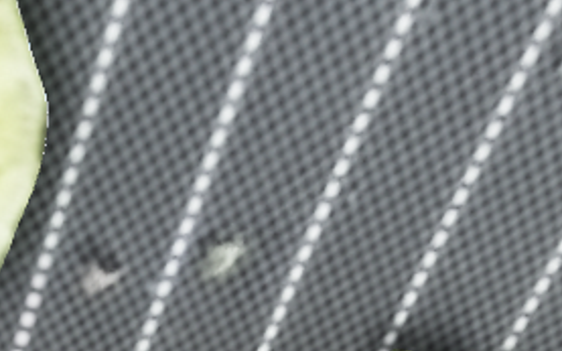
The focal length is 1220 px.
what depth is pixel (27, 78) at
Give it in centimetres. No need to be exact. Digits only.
17
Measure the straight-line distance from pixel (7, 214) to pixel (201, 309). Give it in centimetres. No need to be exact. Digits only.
4
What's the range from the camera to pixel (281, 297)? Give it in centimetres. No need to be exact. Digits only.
20
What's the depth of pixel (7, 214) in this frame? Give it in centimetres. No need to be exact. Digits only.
19
